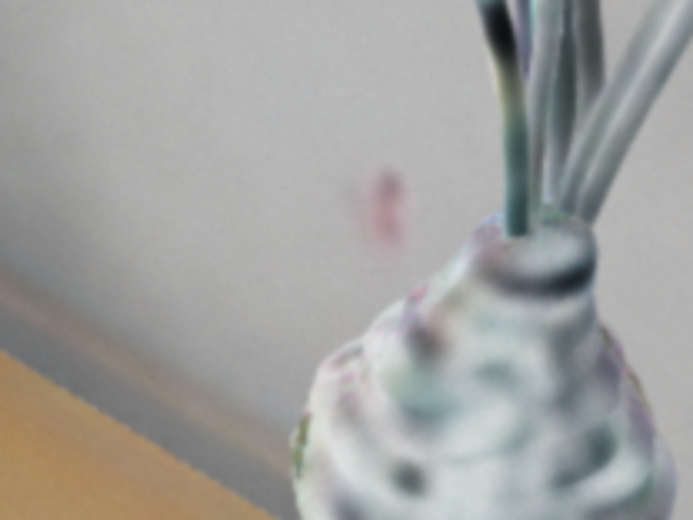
At what distance from the camera does the woven gourd located at [451, 508] appear, in cm? Return JSON.
=> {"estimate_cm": 28.3}
From where this photo was taken, how far away is the spot at pixel [634, 51], in cm? Return JSON.
=> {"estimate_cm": 27.6}
Range to the spot at pixel [478, 421], in cm? Return JSON.
=> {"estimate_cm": 28.2}
i need the depth for the spot at pixel [488, 351]
I need it in cm. Return JSON.
=> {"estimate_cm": 28.1}
